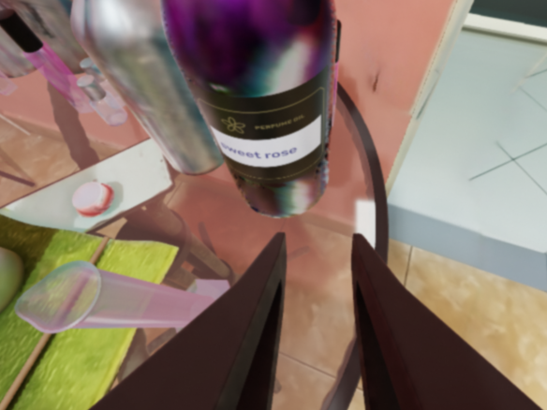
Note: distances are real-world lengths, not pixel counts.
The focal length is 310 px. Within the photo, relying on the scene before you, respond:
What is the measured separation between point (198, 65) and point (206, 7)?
0.092 ft

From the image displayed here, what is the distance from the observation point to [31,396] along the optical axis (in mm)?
273

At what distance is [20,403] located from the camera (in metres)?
0.273

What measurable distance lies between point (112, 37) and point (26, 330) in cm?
24.1

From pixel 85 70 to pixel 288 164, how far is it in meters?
0.261

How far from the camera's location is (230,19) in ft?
0.378

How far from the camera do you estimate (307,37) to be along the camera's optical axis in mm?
127

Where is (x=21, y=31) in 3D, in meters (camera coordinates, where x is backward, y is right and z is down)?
(-0.279, -0.222, -0.159)

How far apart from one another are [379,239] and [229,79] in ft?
0.669

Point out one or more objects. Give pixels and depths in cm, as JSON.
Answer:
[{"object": "pink plastic measuring cylinder", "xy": [139, 302], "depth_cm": 15.9}]

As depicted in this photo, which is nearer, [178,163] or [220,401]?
[220,401]

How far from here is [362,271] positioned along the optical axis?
8.6 centimetres

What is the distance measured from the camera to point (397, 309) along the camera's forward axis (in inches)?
2.61

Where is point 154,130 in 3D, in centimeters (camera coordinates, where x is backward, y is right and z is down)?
(-25.9, -9.5, -6.5)

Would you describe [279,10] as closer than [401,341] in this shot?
No

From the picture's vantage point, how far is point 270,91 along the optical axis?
0.470ft

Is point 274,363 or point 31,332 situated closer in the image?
point 274,363

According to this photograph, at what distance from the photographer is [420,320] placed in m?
0.063
